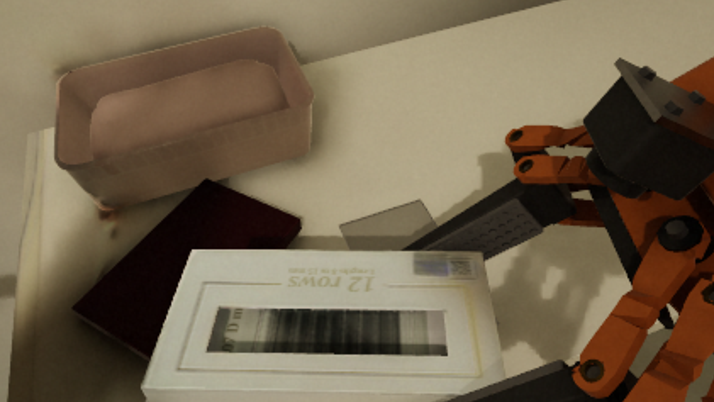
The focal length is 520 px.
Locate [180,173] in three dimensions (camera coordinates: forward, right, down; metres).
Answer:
(0.322, -0.109, -0.017)

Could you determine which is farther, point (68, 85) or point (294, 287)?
point (68, 85)

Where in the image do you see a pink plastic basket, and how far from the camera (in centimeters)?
[129, 107], 34.2 centimeters

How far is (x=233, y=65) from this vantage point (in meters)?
0.371

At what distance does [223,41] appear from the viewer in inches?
14.84

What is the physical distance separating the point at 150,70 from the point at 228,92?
0.068 m

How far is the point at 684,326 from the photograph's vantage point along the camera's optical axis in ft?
0.400

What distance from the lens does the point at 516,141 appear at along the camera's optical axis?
20.2 cm

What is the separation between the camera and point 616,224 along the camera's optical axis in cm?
15.5

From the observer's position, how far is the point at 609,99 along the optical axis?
0.133 m

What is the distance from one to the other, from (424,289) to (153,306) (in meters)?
0.149

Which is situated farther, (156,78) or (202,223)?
(156,78)

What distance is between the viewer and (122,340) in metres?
0.255

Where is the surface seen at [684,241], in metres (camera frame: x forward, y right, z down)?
(0.131, 0.082, 0.010)

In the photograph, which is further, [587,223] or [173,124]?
[173,124]

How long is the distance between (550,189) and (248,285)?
11.7 cm

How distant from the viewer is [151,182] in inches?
12.55
